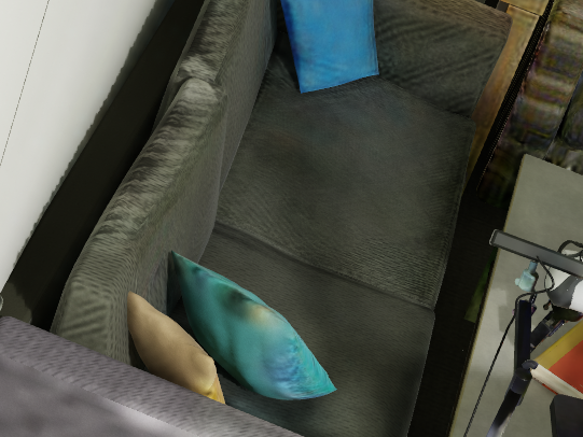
The spot at pixel x=55, y=165 sits 465 centimetres from the camera.
How much farther the blue pillow @ x=334, y=16 is than the teal pillow @ x=238, y=339 from the camera: 103 centimetres.
Of the spot at pixel x=402, y=73 and the spot at pixel x=180, y=188, the one with the larger depth is the spot at pixel x=402, y=73.
